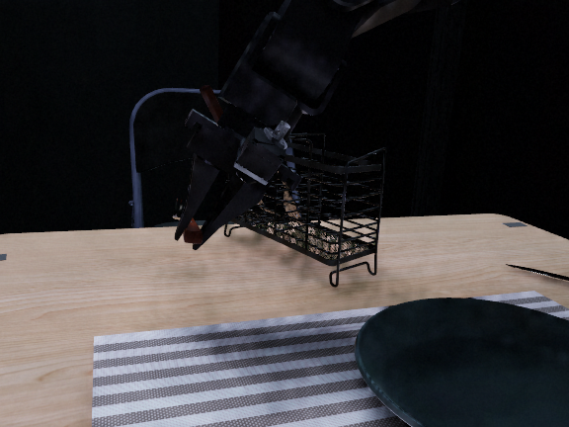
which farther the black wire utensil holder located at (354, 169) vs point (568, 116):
Point (568, 116).
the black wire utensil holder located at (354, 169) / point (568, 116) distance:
158.8 centimetres.
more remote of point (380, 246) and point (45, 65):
Point (45, 65).
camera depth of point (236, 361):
38.6 centimetres.
